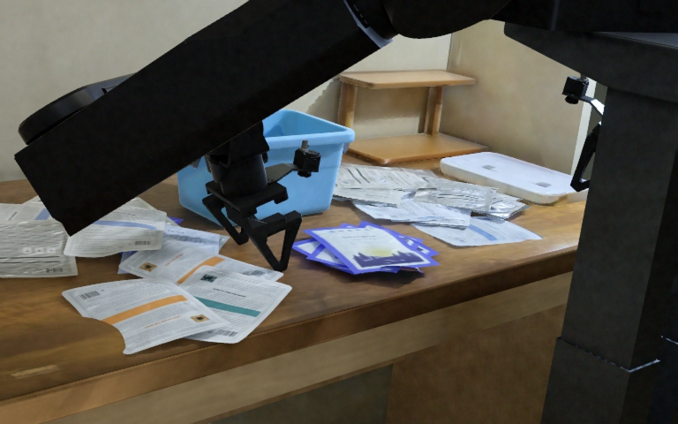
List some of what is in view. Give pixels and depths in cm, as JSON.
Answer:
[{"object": "wooden desk stand", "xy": [381, 150], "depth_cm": 182.9}, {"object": "silver packet", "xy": [405, 180], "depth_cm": 159.8}, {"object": "white packet", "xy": [148, 313], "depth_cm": 100.3}]

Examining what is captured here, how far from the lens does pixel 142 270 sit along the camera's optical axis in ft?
3.656

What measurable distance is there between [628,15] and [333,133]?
2.044ft

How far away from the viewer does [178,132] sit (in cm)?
77.2

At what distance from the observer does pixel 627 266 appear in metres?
0.782

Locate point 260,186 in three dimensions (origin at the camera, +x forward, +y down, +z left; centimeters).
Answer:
(115.3, -3.0, 9.4)

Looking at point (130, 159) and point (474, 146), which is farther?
point (474, 146)

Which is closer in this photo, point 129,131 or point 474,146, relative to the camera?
point 129,131

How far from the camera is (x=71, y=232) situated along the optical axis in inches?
33.39

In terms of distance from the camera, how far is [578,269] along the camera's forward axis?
819 mm

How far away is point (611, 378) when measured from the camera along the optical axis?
0.803 m

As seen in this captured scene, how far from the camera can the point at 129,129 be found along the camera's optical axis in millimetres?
782

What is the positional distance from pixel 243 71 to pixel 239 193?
0.416 m

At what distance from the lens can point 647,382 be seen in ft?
2.669

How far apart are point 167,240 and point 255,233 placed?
0.478 ft

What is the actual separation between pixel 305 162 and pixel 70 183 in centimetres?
42.7

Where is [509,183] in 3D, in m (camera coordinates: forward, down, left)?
(1.651, -0.049, -0.294)

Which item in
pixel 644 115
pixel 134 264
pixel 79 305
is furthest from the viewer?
pixel 134 264
